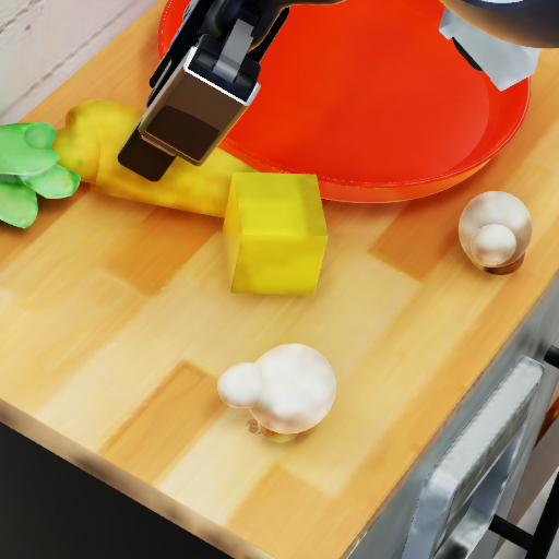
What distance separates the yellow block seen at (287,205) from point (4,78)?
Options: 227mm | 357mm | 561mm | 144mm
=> 144mm
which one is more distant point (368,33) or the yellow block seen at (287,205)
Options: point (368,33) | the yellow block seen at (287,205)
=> point (368,33)
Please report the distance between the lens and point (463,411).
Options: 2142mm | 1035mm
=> 1035mm
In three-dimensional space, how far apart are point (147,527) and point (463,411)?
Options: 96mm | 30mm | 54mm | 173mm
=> 173mm
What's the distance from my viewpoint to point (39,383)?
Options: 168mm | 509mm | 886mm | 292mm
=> 886mm
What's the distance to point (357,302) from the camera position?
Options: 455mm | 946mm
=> 946mm
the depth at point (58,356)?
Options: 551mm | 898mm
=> 898mm
